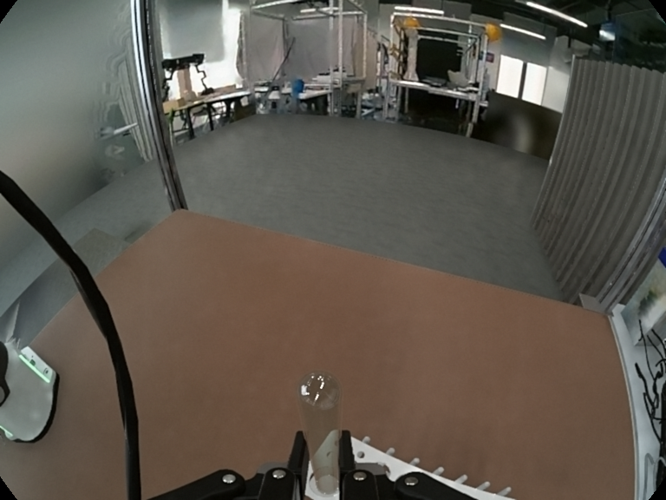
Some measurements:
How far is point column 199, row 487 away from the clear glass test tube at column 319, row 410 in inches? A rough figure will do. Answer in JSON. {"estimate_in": 2}
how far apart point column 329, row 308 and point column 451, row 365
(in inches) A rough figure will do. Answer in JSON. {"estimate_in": 9}
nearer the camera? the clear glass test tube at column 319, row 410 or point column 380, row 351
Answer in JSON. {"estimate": "clear glass test tube at column 319, row 410"}
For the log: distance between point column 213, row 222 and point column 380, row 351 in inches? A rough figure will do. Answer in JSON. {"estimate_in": 20}
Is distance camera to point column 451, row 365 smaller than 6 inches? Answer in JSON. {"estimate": false}
